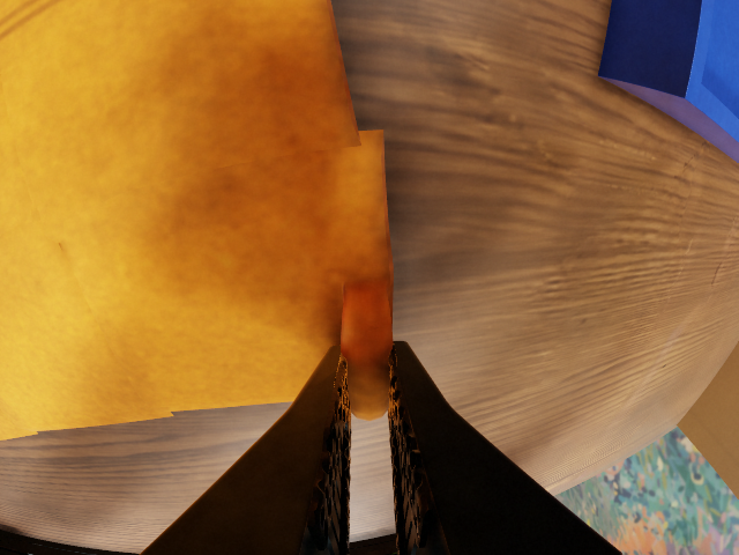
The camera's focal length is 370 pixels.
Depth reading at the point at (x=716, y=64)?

About 10.4 cm.

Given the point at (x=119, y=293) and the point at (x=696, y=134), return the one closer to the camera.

That would be the point at (x=119, y=293).

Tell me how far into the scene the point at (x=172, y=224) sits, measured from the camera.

Close to 7.7 cm.

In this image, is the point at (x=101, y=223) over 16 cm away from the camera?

No

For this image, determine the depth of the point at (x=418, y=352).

Looks like 15.4 cm.

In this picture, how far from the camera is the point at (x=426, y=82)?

Looks like 9.6 cm.

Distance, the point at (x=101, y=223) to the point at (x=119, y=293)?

Somewhere around 2.0 cm.

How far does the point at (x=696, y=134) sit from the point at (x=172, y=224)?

~22.8 cm

